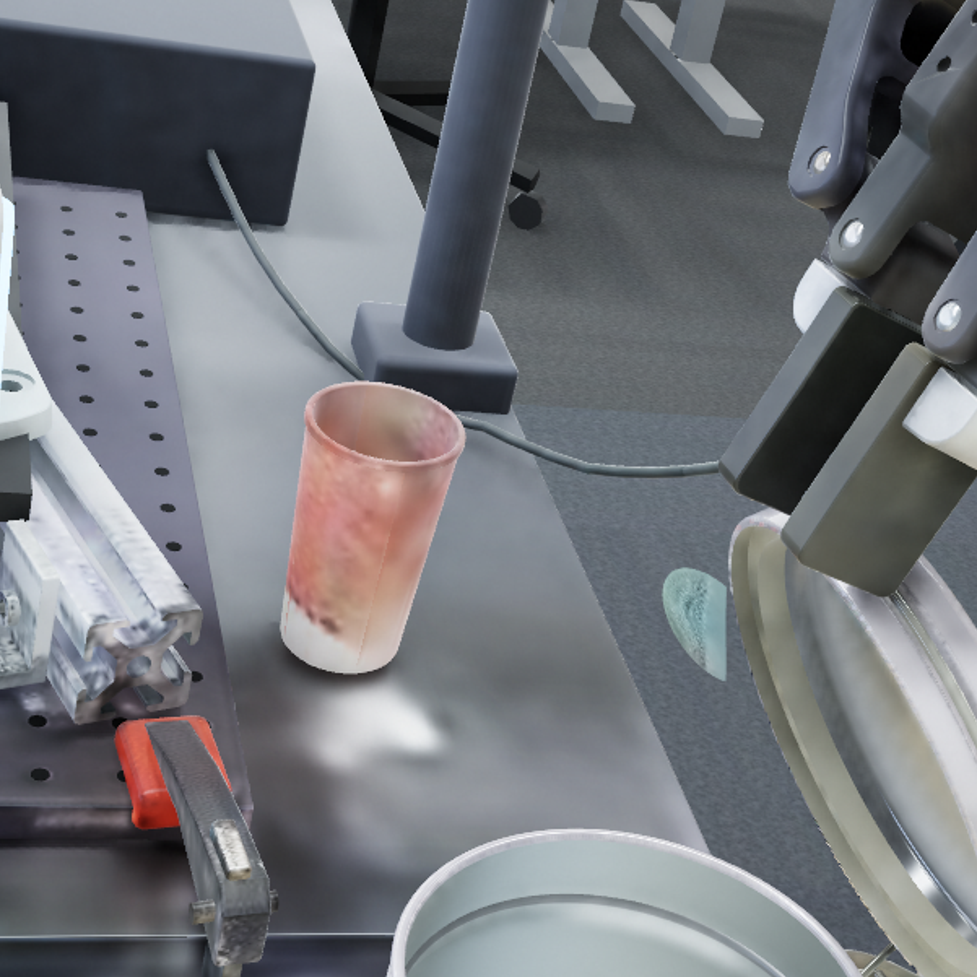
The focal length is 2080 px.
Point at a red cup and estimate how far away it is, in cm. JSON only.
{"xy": [364, 516], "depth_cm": 68.5}
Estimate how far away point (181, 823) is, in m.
0.598
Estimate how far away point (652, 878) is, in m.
0.410
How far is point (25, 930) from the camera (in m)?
0.582
